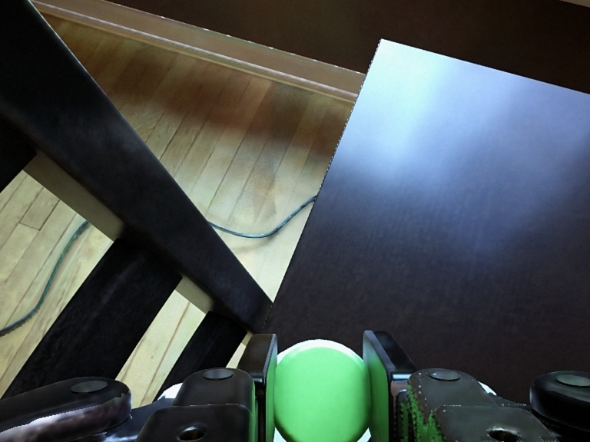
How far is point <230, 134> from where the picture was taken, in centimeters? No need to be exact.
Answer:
130
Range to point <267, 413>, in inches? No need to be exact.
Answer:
3
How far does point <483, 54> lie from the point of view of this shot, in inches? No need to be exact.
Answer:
42
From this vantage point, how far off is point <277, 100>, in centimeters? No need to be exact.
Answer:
135
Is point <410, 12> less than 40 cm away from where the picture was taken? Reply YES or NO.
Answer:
NO
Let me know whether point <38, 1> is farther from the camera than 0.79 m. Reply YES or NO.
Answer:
YES
